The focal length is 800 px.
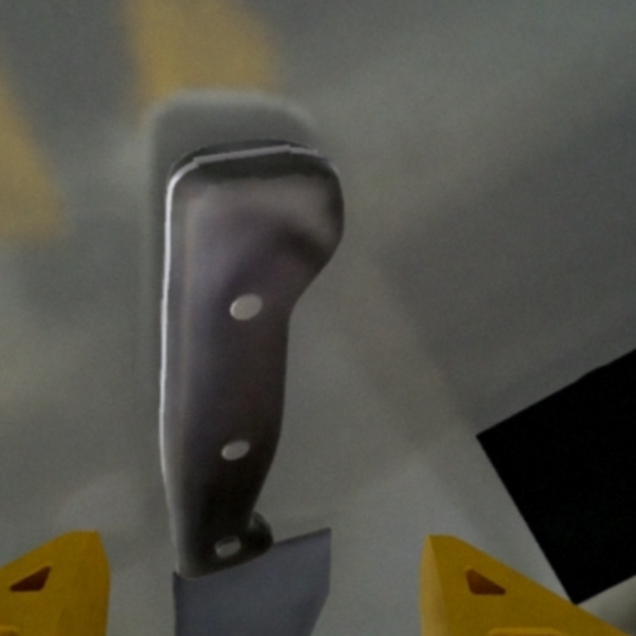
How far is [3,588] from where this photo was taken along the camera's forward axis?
10.4 centimetres

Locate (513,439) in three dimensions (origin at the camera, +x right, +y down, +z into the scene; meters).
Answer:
(0.047, 0.029, 0.192)

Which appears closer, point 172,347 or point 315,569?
point 172,347

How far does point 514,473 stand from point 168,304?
0.09m

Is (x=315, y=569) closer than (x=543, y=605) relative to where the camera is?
No

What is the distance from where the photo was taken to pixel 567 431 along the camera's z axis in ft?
0.61

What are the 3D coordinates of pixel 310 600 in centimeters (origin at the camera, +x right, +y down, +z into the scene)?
(-0.3, 8.7, 24.7)

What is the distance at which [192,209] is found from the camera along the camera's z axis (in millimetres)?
122

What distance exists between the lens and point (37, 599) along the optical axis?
102 mm

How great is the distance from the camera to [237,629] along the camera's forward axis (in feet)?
0.79

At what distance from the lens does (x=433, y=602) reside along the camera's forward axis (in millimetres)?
113

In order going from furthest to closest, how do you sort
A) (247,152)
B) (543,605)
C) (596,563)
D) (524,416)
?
(524,416), (596,563), (247,152), (543,605)

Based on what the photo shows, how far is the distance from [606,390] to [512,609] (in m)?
0.10

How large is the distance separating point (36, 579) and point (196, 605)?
118mm

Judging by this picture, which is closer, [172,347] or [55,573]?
[55,573]

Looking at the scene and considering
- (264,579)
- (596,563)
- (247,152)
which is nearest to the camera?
(247,152)

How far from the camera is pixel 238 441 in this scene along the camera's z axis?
16.2cm

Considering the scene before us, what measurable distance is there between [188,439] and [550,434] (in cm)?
8.6

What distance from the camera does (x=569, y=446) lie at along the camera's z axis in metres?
0.18

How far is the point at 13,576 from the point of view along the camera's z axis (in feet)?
0.35

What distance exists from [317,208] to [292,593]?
148mm

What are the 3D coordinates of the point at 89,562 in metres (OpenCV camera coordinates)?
(-0.033, 0.035, 0.114)
